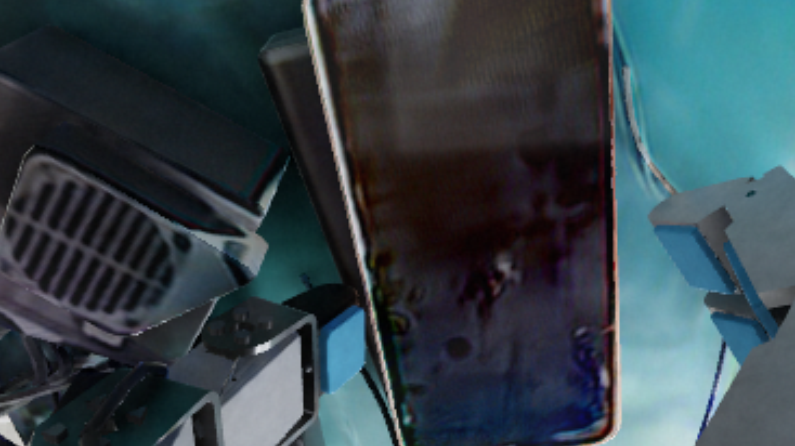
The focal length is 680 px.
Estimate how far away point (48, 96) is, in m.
0.169
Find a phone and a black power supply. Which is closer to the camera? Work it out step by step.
Phone: pixel (527, 340), depth ≈ 21.3 cm
Black power supply: pixel (33, 234), depth ≈ 16.9 cm
Comparison: 16.9 < 21.3
Closer: black power supply
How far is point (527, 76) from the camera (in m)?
0.175
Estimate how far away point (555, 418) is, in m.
0.228
